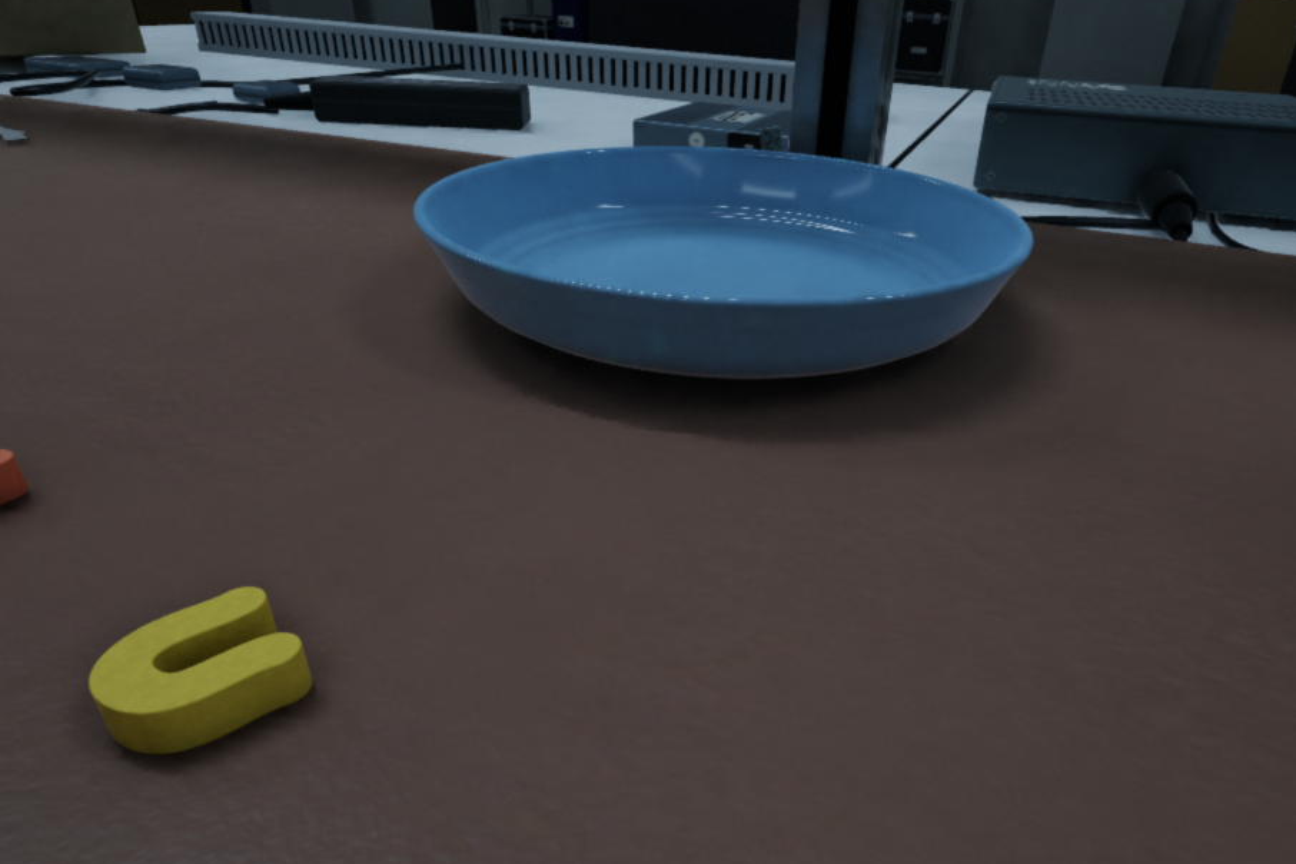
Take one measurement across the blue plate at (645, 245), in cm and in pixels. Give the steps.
Actual size ~ 15.3 cm
Opposite edges: (433, 248), (1011, 277)
Apparent size = sqrt((1011 - 433)**2 + (277 - 248)**2) = 579 px
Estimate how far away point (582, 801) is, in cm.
11.2
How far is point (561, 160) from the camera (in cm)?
33.6
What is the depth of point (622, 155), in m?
0.351
